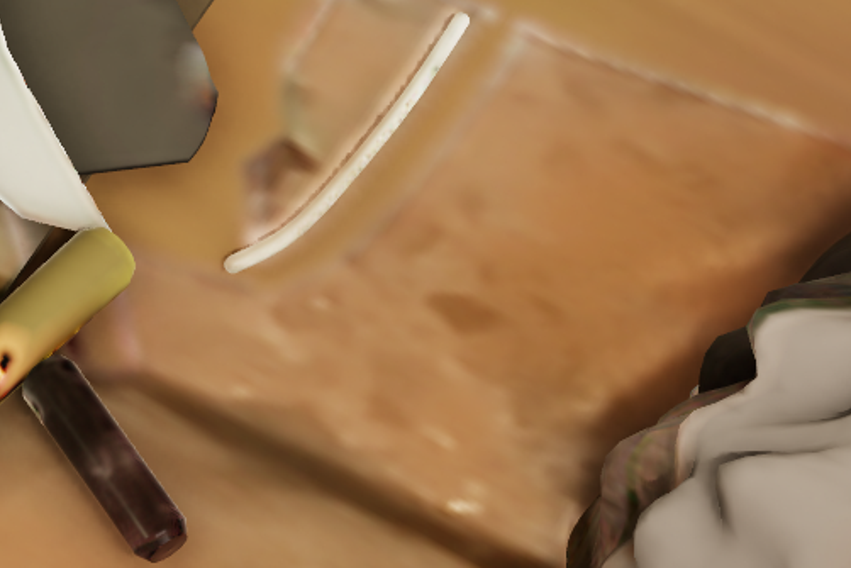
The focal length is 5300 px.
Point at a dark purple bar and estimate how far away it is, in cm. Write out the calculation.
Pixel: (73, 395)
Edge pixels: (37, 364), (172, 554)
Apparent size = √((172 − 37)² + (554 − 364)²) = 233 px
Actual size ≈ 4.6 cm
Depth = focal length × actual size ÷ apparent size = 5300 × 4.6 ÷ 233 = 104.6 cm
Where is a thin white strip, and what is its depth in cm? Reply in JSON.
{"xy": [375, 138], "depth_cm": 107.7}
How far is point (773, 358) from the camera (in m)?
1.006
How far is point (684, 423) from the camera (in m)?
1.009
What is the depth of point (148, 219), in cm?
106.8
